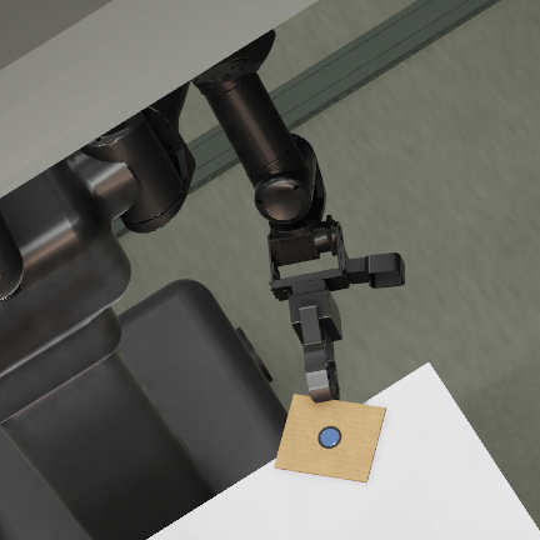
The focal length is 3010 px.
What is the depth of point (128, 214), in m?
3.581
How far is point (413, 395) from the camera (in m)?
3.879
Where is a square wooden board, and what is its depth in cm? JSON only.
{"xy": [310, 430], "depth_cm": 388.6}
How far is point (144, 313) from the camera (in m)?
4.506
